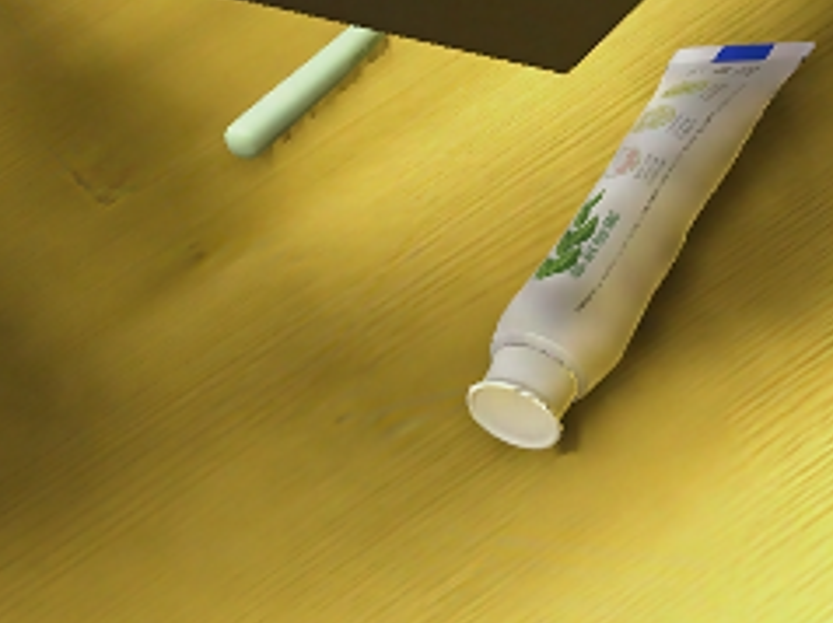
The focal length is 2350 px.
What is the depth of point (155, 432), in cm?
75.6
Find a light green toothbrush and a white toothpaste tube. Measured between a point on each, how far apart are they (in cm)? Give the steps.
Light green toothbrush: at (288, 106), depth ≈ 84.3 cm
White toothpaste tube: at (610, 299), depth ≈ 69.0 cm
Gap in the image plane ≈ 13.2 cm
Depth gap = 84.3 − 69.0 = 15.3 cm
Straight-line distance = √(gap in the image plane² + depth gap²) = √(13.2² + 15.3²) = 20.2 cm
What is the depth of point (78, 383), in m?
0.788
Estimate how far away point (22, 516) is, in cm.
74.9
